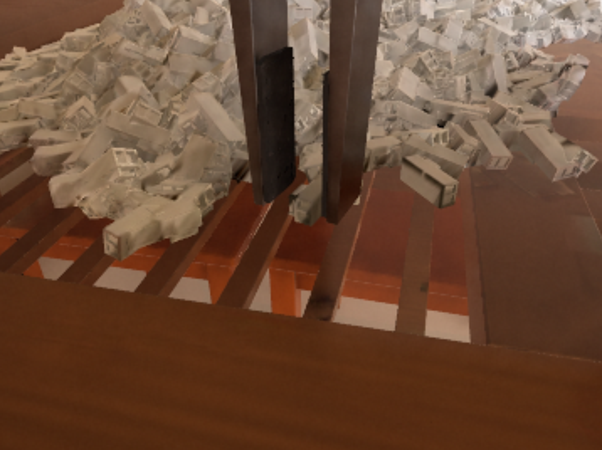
1. narrower than 1 inch, the loose off-white housing located at (426, 180)? Reply YES or NO.
YES
